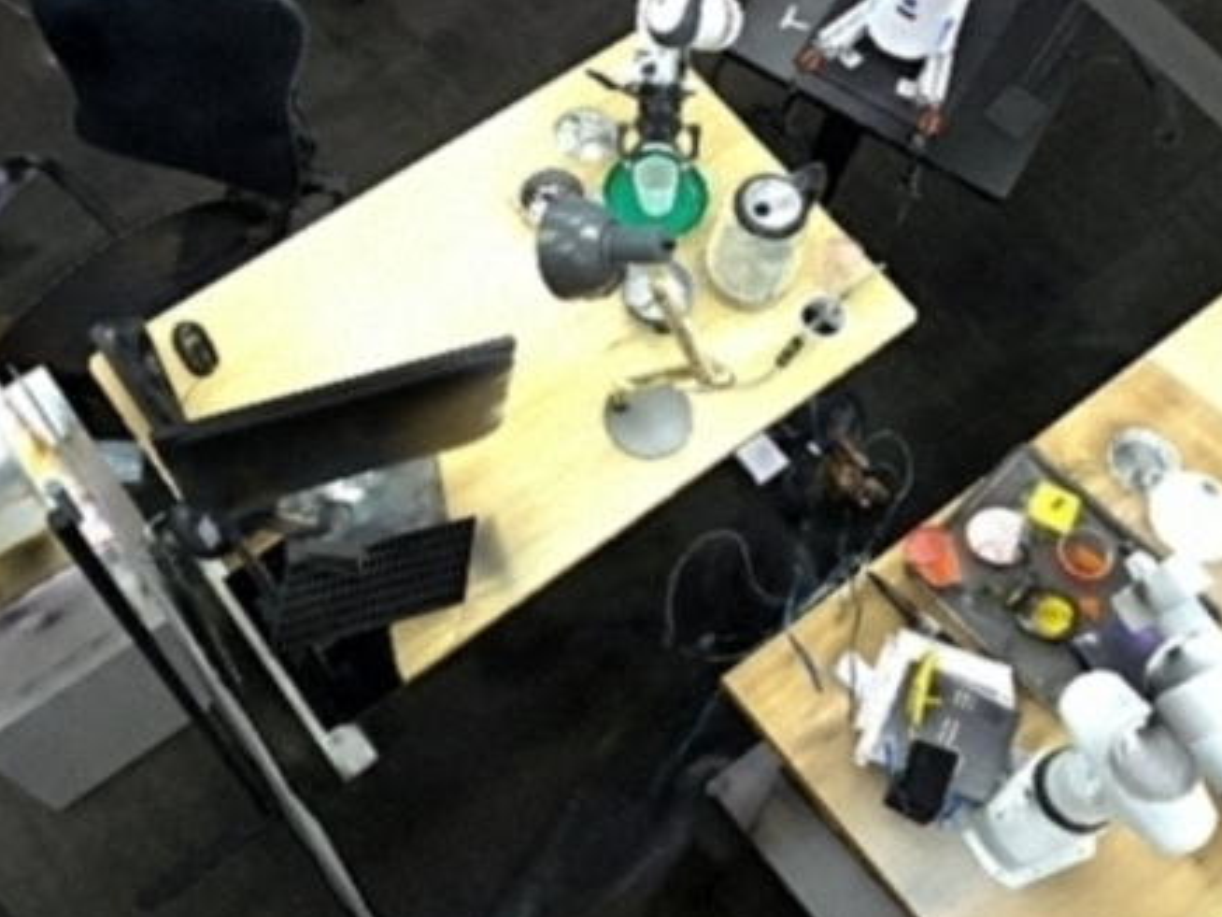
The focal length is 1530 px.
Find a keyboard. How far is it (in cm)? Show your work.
Pixel: (438, 556)
Opposite edges: (277, 610), (470, 557)
Size in the image = sqrt((470 - 277)**2 + (610 - 557)**2) = 200 px
Real size ~ 31.6 cm
Distance = focal length * real size / size in the image = 1530 * 31.6 / 200 = 241.7 cm
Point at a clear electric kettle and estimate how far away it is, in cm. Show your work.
Pixel: (752, 259)
Opposite edges: (720, 217), (803, 245)
Size in the image = sqrt((803 - 720)**2 + (245 - 217)**2) = 88 px
Real size ~ 14.0 cm
Distance = focal length * real size / size in the image = 1530 * 14.0 / 88 = 243.4 cm
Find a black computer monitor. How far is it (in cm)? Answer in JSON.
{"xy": [393, 447], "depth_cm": 222.7}
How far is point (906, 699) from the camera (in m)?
2.383
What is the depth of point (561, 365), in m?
2.573
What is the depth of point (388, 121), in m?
3.719
